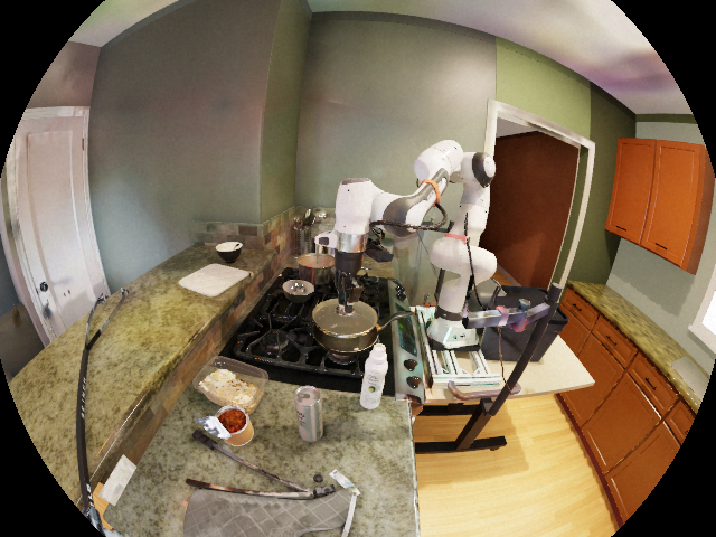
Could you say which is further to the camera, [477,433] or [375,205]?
[477,433]

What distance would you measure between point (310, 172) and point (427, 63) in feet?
3.343

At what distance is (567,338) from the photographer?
1.506 meters

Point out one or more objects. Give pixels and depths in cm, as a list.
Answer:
- stovetop (239,344): 73.3 cm
- glass pot lid (349,326): 67.4 cm
- white rectangular mat (222,278): 81.5 cm
- grey oven mitt (278,521): 28.3 cm

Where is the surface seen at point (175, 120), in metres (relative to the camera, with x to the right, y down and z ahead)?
(-0.917, -0.743, 0.888)

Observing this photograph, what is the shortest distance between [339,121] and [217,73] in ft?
2.485

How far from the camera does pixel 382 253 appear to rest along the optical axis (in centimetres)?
63.8

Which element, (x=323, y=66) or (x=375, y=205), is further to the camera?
(x=323, y=66)

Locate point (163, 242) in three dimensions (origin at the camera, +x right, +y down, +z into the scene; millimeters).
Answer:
(-1103, -149, 1148)

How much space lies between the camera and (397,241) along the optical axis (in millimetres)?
1598

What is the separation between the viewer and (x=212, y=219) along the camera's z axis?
1084 mm

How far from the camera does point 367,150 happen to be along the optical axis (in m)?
1.394

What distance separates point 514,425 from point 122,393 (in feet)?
6.922

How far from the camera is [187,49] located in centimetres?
73.2

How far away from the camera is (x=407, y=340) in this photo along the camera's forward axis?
0.921 meters

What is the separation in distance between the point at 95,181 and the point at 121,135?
45.7 cm

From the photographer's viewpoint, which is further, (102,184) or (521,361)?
(102,184)

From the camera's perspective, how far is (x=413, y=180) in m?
1.445
